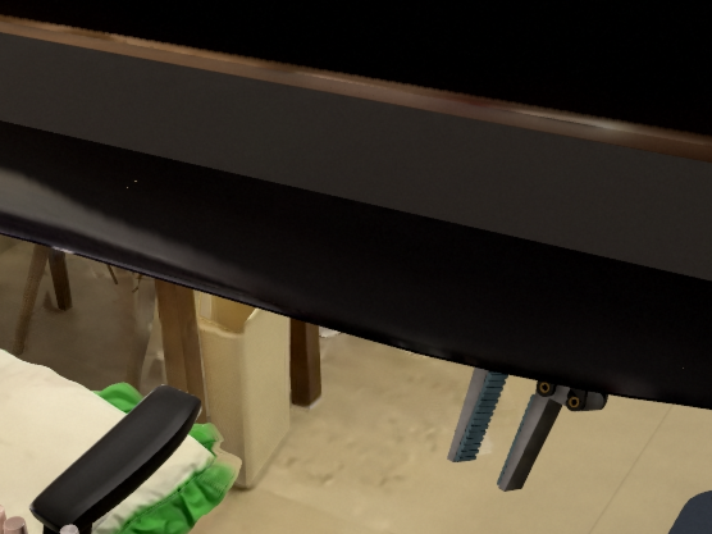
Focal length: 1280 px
(1) Along the viewing direction, how far away is the point at <246, 215>, in inches? Roughly is fine.
Solution: 22
(2) Distance of the black office chair near <62, 506> relative to the point at <124, 118>, in inches? Roughly is fine.
Solution: 29
(3) How far back from the lens is the point at <694, 81>, in inches? Roughly is fine.
Solution: 16
